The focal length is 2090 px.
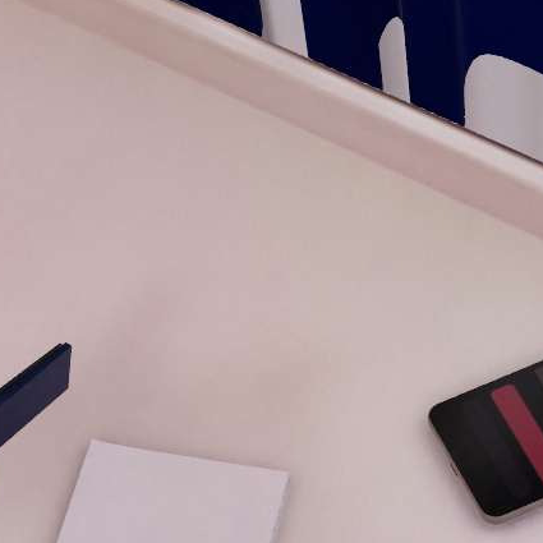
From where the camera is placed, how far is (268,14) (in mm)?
1519

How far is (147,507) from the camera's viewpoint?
1051mm

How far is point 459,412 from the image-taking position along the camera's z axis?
1061 mm

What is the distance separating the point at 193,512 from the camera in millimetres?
1046

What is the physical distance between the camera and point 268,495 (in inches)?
41.27

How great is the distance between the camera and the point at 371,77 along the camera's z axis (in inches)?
54.09

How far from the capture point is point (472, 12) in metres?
1.38
